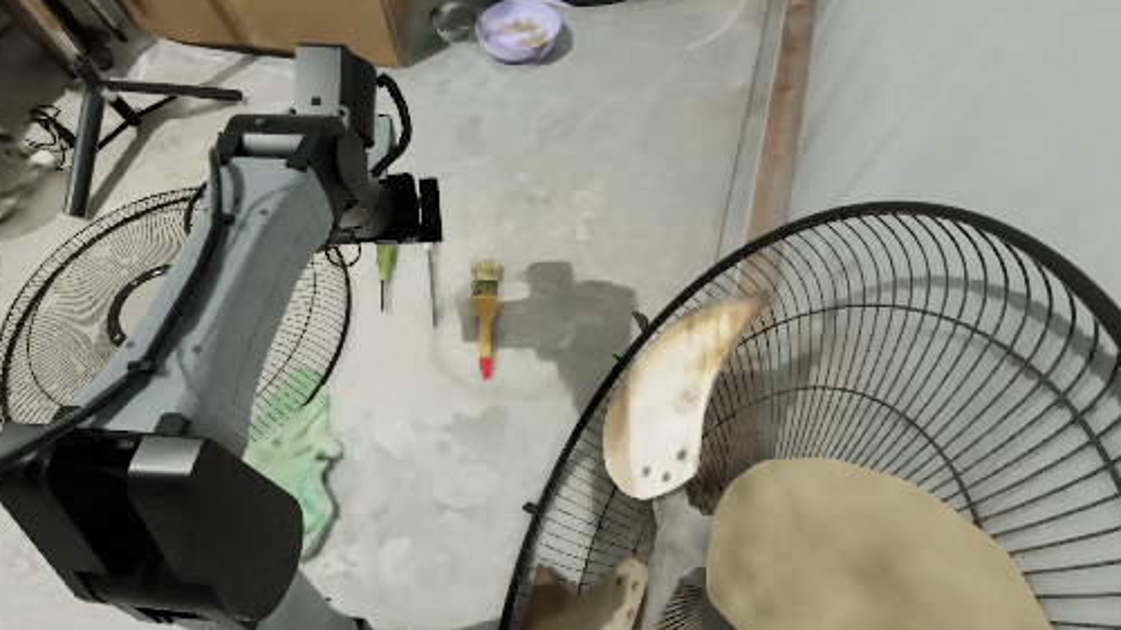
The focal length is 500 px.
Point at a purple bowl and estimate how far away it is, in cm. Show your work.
Location: (501, 36)
Endpoints: (475, 32), (557, 32)
Size in pixels = 557 - 475 = 82 px
Actual size: about 16.7 cm
Depth = focal length * actual size / size in pixels = 500 * 16.7 / 82 = 101.8 cm
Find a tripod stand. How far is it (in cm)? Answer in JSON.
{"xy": [88, 126], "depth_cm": 87.0}
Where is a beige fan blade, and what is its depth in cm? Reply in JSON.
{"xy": [864, 604], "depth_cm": 26.2}
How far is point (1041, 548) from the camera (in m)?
0.228
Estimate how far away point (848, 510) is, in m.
0.283
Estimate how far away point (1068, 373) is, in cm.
24.4
